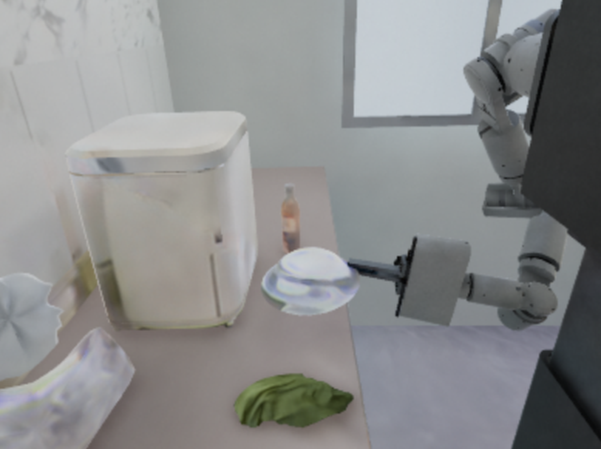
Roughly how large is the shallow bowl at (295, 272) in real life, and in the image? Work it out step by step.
Physical size ≈ 16.9 cm
Opposite edges: (263, 280), (359, 280)
Apparent size = 359 − 263 = 96 px
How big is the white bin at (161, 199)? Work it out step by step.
Physical size ≈ 39.2 cm
Opposite edges: (154, 112), (172, 328)
Apparent size = √((172 − 154)² + (328 − 112)²) = 217 px
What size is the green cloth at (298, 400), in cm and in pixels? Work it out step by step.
Physical size ≈ 15.8 cm
Opposite edges: (236, 400), (352, 400)
Apparent size = 352 − 236 = 116 px
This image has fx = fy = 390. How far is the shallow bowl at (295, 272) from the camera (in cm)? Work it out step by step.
Depth = focal length × physical size / apparent size = 390 × 16.9 / 96 = 68.7 cm
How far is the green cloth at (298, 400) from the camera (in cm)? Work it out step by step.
Depth = focal length × physical size / apparent size = 390 × 15.8 / 116 = 53.1 cm
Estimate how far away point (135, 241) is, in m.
0.60
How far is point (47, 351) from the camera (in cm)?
49.8
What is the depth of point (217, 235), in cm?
61.2
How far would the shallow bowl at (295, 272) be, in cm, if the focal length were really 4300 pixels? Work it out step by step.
Depth = focal length × physical size / apparent size = 4300 × 16.9 / 96 = 757.0 cm
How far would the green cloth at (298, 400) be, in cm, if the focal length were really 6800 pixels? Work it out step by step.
Depth = focal length × physical size / apparent size = 6800 × 15.8 / 116 = 926.2 cm
